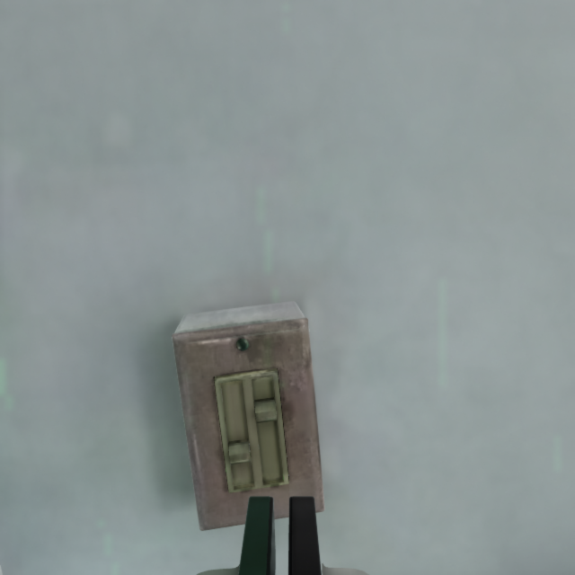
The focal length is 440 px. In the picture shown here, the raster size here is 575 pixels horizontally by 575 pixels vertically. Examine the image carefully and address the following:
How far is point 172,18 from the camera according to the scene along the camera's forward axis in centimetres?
24.1

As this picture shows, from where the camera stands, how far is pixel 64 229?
252mm

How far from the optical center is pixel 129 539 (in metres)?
0.287

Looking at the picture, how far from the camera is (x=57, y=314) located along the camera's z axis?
25.9 cm

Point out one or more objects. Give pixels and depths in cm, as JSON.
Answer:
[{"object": "switch", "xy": [223, 348], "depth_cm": 22.5}]

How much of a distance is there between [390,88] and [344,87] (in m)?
0.028

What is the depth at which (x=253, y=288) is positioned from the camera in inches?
10.65

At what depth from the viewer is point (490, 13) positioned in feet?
0.857

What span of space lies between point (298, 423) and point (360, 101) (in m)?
0.189

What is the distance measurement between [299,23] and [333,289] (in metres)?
0.155

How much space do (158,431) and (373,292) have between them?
16.2cm

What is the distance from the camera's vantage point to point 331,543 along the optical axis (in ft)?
1.004

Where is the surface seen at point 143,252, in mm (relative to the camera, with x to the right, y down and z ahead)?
(-85, -21, 259)

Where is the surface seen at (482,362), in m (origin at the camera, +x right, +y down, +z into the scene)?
(0.132, 0.051, 0.298)

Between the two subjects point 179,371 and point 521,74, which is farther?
point 521,74

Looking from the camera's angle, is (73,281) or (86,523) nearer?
(73,281)

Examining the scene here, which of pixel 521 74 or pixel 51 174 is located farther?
pixel 521 74

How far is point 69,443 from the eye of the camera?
27.2 cm
